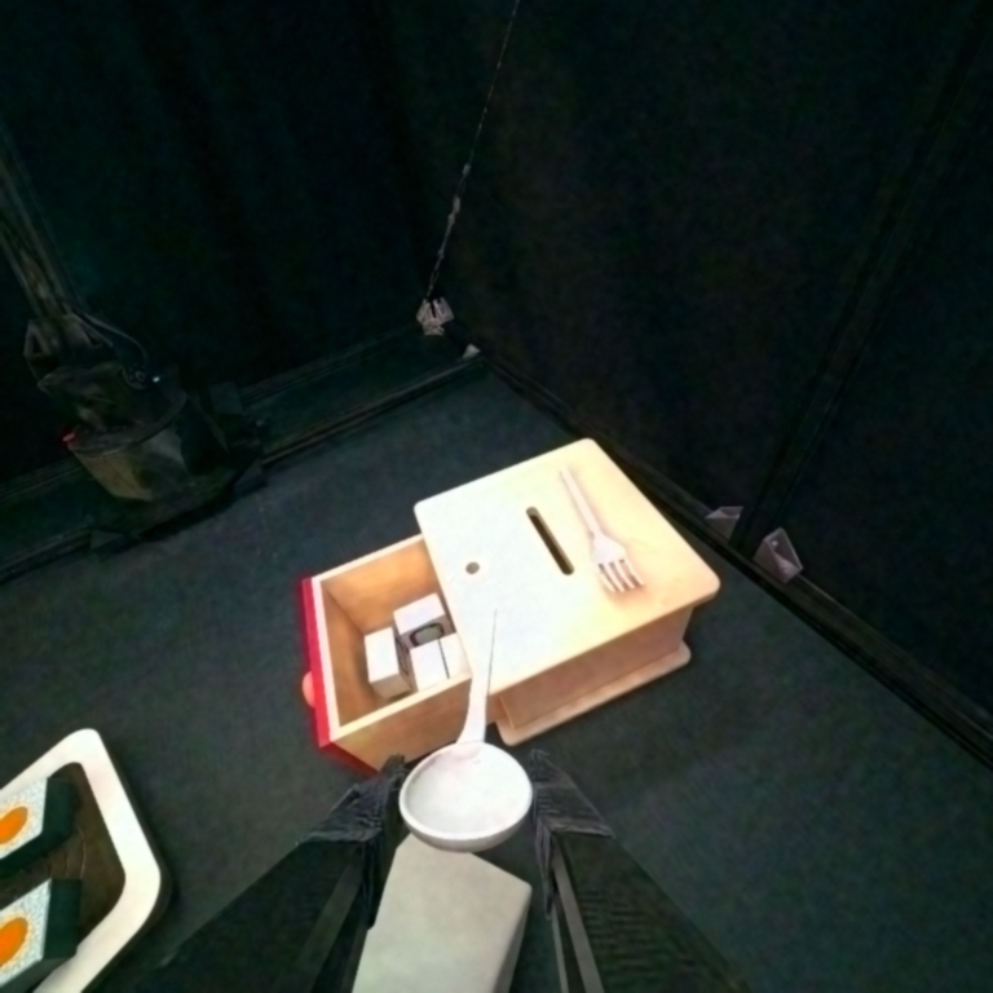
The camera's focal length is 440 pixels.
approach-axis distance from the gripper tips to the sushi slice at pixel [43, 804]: 11.3 cm
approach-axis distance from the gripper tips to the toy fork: 15.6 cm
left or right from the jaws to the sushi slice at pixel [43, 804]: Left
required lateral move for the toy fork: Right
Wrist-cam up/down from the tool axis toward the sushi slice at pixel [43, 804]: Down
